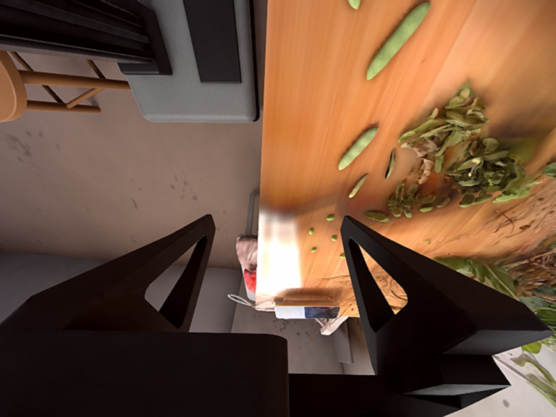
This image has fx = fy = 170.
Report the distance the green pod at [355, 151] lies ahead of the fingertips along the gripper's heading. Roughly is fine. Spell it out. four inches
How far left or right should I steer the arm to line up with the empty husk at [427, 126]? Roughly is fine. Spell it out. six inches to the right
In this image, is the pod at [411, 18] less than 10 inches from the tips of the fingers? Write 1 for yes and 0 for no. 1
Give the along-axis distance from the fingertip plane to the empty husk at [427, 126]. Roughly is fine. Spell it out. four inches
Work out how far point [302, 308] is from the camera's viewpoint. Roughly is fine. Spell it out. fifteen inches
how far till the fingertips are even with point [452, 106]
Roughly is fine. Spell it out. four inches
What's the approach distance from the fingertips to point [352, 156]? Roughly is fine. Spell it out. four inches
Sighting down the gripper, is the green pod at [355, 151] within 2 inches of that line? Write 1 for yes and 0 for no. 0
